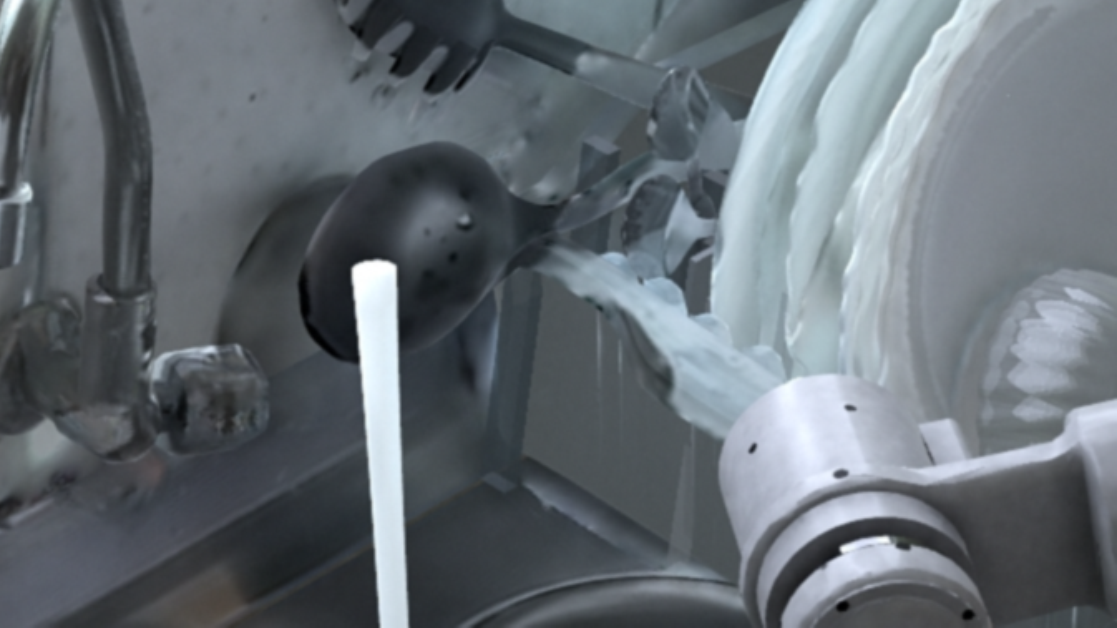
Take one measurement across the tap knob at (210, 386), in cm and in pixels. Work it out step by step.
Real size ≈ 3.6 cm
Endpoints: (209, 345), (213, 453)
Size in pixels = √((213 − 209)² + (453 − 345)²) = 108 px
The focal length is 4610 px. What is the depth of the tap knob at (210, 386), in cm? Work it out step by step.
Depth = focal length × real size / size in pixels = 4610 × 3.6 / 108 = 153.7 cm
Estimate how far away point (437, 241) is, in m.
1.546
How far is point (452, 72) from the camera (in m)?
1.581
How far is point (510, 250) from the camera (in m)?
1.592
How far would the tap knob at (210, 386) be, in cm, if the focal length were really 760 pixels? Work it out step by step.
Depth = focal length × real size / size in pixels = 760 × 3.6 / 108 = 25.3 cm
